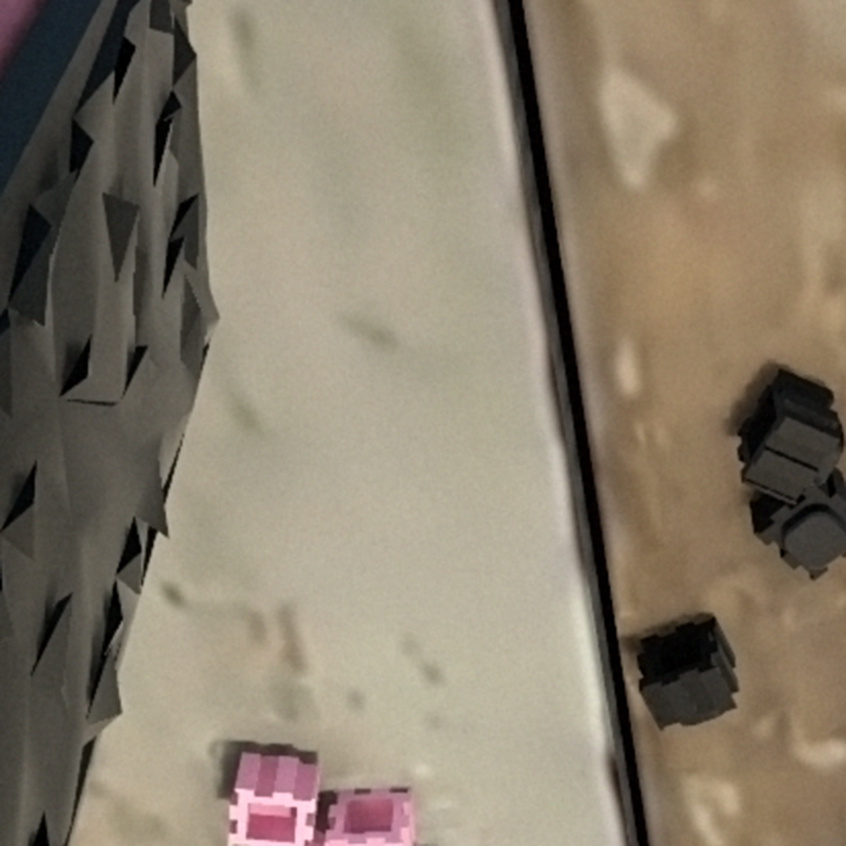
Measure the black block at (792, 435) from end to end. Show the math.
Real size ≈ 1.1 cm
Opposite edges: (764, 493), (818, 385)
Size in pixels = √((818 - 764)² + (493 - 385)²) = 121 px
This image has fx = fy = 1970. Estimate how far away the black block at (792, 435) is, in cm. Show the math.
Distance from the camera = focal length · real size / size in pixels = 1970 · 1.1 / 121 = 17.9 cm
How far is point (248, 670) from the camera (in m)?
0.187
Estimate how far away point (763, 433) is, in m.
0.171
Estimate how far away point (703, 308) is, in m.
0.166
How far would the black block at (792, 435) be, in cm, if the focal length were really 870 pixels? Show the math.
Distance from the camera = focal length · real size / size in pixels = 870 · 1.1 / 121 = 7.9 cm
